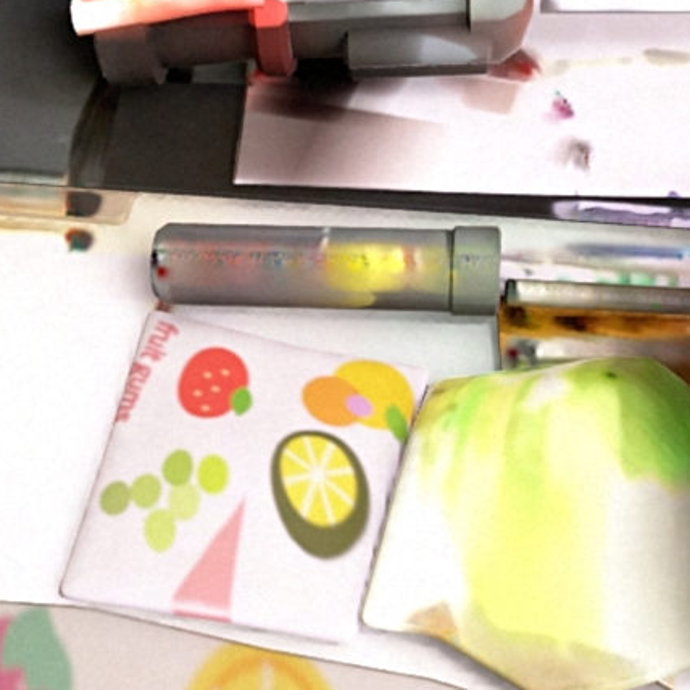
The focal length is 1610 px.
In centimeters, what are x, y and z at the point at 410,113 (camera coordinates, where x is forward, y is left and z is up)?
(41.3, -1.6, 5.9)

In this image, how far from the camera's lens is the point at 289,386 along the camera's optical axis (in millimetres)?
354

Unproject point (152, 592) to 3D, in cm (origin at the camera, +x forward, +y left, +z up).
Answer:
(32.0, 3.8, -4.9)

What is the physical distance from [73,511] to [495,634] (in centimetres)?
9.3

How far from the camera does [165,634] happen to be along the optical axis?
12.43 inches

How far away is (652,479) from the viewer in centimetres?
32.4

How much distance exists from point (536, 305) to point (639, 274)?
0.03 meters

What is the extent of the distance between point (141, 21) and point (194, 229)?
62 mm

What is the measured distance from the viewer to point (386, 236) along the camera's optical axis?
36.4 centimetres

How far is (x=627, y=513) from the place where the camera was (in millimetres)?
319

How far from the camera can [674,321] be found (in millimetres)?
366

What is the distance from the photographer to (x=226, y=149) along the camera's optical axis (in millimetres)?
409

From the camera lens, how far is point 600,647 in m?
0.30
